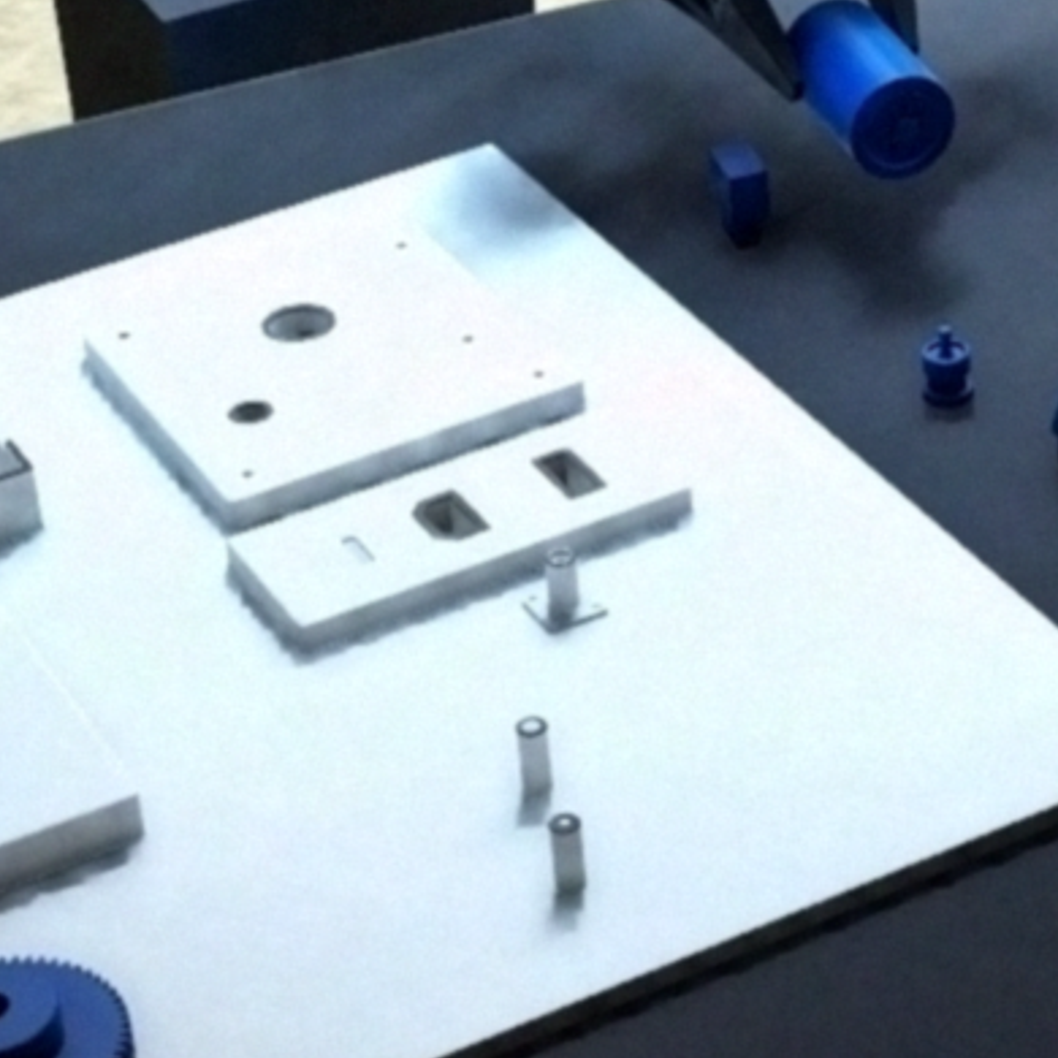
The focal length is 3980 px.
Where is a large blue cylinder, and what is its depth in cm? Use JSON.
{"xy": [855, 93], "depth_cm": 115.7}
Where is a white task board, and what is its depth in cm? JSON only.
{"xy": [58, 647], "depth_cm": 104.5}
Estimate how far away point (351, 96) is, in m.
1.317
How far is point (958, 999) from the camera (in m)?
0.906
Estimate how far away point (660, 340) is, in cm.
115.5
